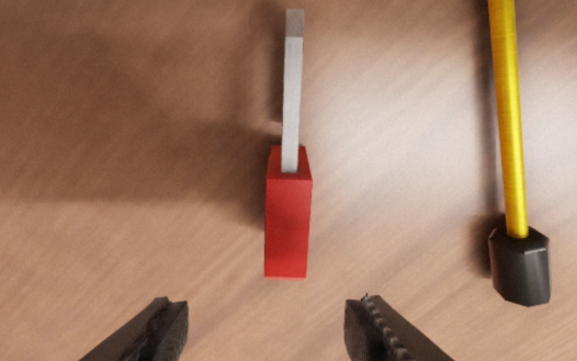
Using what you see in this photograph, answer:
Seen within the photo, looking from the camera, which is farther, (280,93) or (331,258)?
(331,258)

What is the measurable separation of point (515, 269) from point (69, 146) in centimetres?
21.4

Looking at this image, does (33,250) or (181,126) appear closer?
(181,126)

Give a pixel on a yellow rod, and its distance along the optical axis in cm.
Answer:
[513, 259], 14.5 cm

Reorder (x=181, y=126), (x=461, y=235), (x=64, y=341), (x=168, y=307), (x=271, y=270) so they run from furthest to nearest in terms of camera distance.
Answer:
(x=64, y=341)
(x=461, y=235)
(x=181, y=126)
(x=271, y=270)
(x=168, y=307)

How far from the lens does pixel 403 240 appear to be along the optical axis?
0.165 meters

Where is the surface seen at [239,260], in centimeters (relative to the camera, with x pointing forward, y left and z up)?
(16.9, 2.6, -4.2)

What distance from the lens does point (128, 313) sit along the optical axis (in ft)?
0.596

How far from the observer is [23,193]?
0.153 m

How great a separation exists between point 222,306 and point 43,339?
0.364 ft

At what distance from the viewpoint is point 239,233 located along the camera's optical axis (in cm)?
16.2

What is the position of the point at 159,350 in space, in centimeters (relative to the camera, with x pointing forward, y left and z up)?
(6.8, 2.8, -3.6)

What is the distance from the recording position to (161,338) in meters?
0.070

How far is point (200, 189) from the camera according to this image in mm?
153

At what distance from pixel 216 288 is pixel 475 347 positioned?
6.13 inches

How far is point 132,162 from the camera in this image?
0.147 metres

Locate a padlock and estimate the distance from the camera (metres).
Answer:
(291,196), 0.108 metres

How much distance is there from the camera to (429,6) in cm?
12.3
